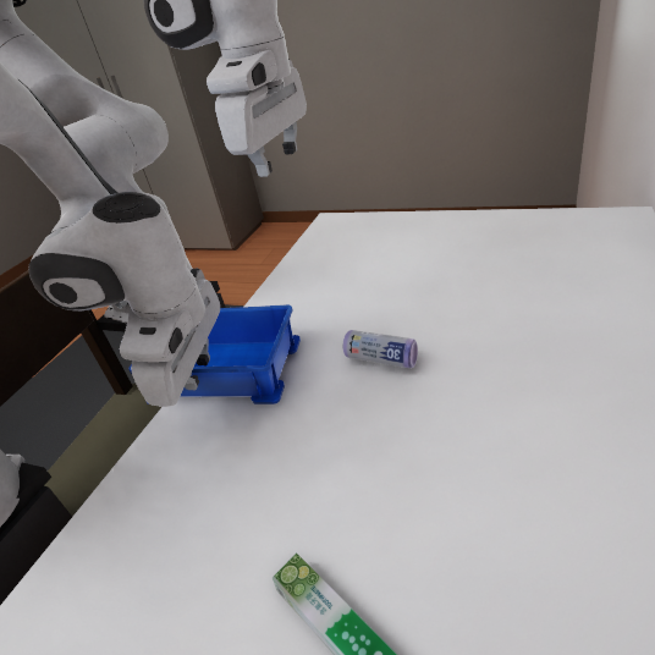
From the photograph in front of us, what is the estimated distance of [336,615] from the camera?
46.2 cm

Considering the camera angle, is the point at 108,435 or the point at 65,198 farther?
the point at 108,435

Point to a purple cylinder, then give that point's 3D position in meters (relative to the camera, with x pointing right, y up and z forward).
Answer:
(378, 342), at (0.079, -0.022, 0.745)

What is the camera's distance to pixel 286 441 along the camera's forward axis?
0.678m

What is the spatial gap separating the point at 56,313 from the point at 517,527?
0.845m

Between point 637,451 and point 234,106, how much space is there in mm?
647

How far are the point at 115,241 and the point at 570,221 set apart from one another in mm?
929

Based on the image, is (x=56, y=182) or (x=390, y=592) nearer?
(x=390, y=592)

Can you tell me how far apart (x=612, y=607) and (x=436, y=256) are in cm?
70.0

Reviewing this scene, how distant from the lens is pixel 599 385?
660 millimetres

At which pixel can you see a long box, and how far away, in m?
(358, 650), 0.436 m

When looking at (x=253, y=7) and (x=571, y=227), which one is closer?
(x=253, y=7)

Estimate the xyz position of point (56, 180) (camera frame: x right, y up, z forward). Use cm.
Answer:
(-33.7, 18.4, 59.0)

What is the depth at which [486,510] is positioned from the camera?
54.7 cm

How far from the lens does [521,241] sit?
3.299 ft

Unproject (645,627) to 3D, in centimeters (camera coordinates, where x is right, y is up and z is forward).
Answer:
(28.1, -26.4, 43.5)

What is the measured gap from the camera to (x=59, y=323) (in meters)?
0.910

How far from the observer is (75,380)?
2209 mm

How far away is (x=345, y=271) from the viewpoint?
40.59 inches
